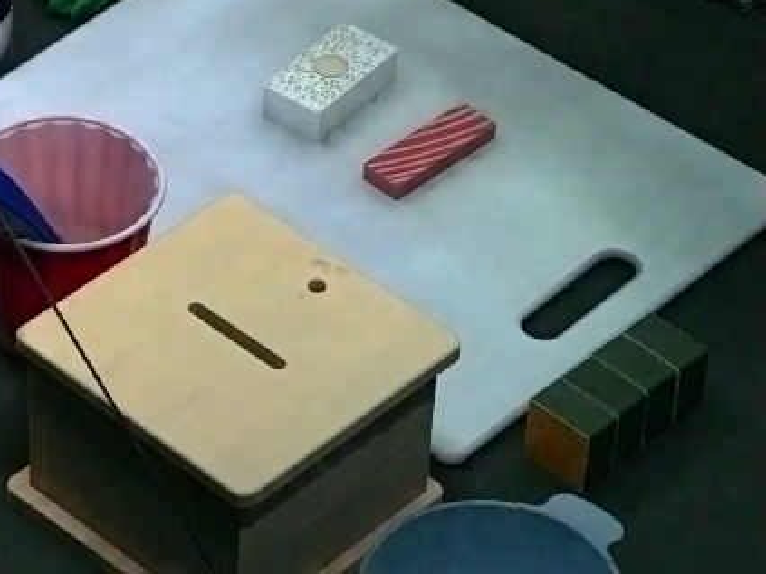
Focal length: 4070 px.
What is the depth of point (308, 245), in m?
1.921
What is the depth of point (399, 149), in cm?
211.3
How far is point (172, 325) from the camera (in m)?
1.881
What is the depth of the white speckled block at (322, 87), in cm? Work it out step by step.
Physical size ~ 7.6 cm
Opposite edges: (277, 124), (383, 39)
Size in the image = sqrt((383 - 277)**2 + (124 - 39)**2) = 136 px
Distance from the camera = focal length * physical size / size in the image = 4070 * 7.6 / 136 = 227.4 cm
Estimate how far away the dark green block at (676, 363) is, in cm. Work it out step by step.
Physical size ~ 5.1 cm
Opposite edges: (648, 313), (700, 404)
Size in the image = sqrt((700 - 648)**2 + (404 - 313)**2) = 105 px
Distance from the camera = focal length * physical size / size in the image = 4070 * 5.1 / 105 = 197.7 cm
